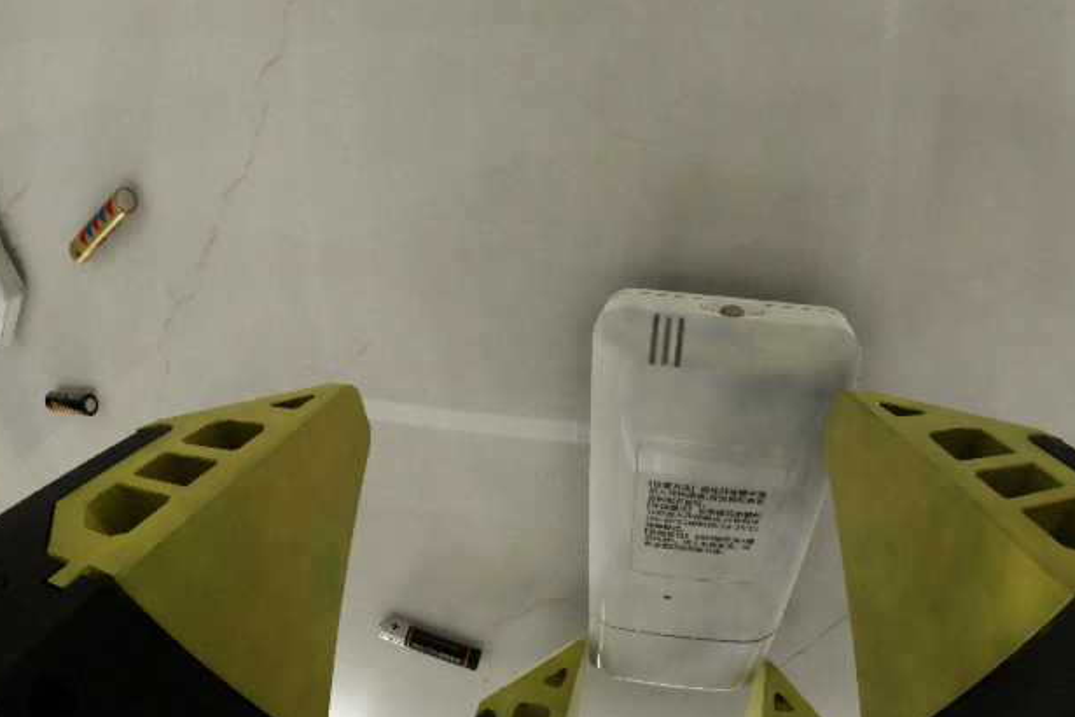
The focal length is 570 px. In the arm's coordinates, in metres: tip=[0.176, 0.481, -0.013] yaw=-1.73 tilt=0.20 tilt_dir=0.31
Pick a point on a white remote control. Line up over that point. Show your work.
White remote control: pixel (710, 373)
Where the gripper would land: (600, 367)
Gap right in the image: about 0.021 m
Gap up in the image: about 0.002 m
Image right, in the arm's axes = (cos(yaw), sin(yaw)) = (cos(-1.73), sin(-1.73)) = (-0.159, -0.987)
Image up, in the arm's axes = (-sin(yaw), cos(yaw)) = (0.987, -0.159)
Move = gap right * image right + gap up * image up = 0.021 * (-0.159, -0.987) + 0.002 * (0.987, -0.159) = (-0.001, -0.021) m
New position = tip + move = (0.176, 0.481) + (-0.001, -0.021) = (0.175, 0.460) m
Length of the move = sqrt((-0.001)^2 + (-0.021)^2) = 0.021 m
Already lined up (within 0.02 m)? 0.021 >= 0.02, so no
